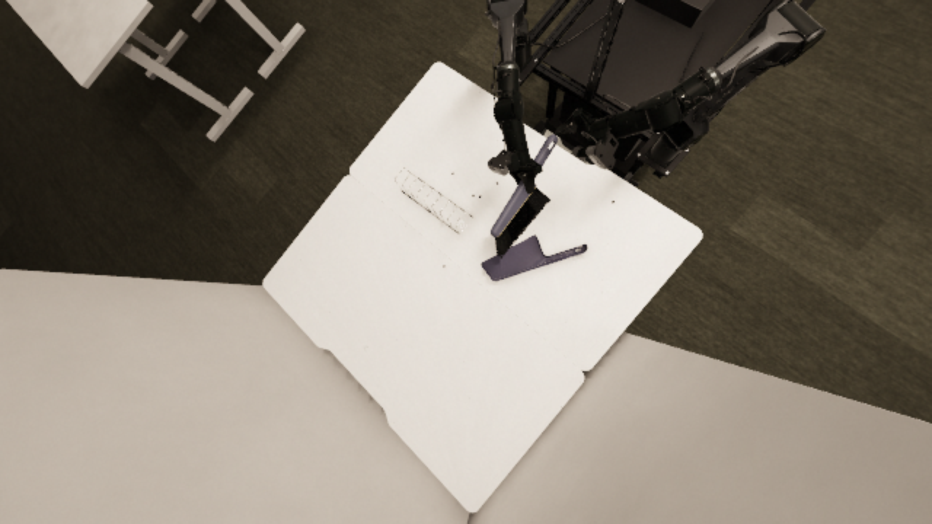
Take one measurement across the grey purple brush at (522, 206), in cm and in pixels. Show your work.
True span ≈ 19.9 cm
Opposite edges: (495, 239), (537, 188)
Span in the image = √((537 - 495)² + (239 - 188)²) = 66 px
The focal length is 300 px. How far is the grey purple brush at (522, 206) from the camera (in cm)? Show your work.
Depth = focal length · true span / span in the image = 300 · 19.9 / 66 = 90.5 cm
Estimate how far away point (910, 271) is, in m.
1.443
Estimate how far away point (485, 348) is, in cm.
105.6
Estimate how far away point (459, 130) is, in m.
1.188
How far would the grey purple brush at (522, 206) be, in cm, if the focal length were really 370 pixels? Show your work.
Depth = focal length · true span / span in the image = 370 · 19.9 / 66 = 111.6 cm
